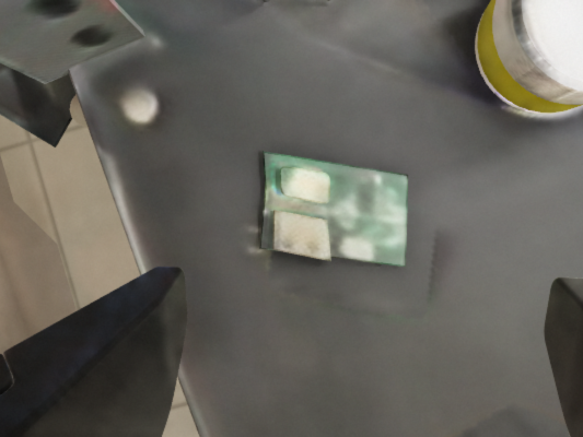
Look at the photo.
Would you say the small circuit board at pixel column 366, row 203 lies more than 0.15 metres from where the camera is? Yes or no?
yes
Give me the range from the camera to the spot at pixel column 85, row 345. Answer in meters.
0.079
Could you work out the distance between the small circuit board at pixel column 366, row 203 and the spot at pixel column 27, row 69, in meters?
0.091
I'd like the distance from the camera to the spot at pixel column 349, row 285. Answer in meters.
0.188
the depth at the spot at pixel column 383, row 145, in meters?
0.187
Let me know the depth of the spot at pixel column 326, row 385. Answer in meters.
0.189
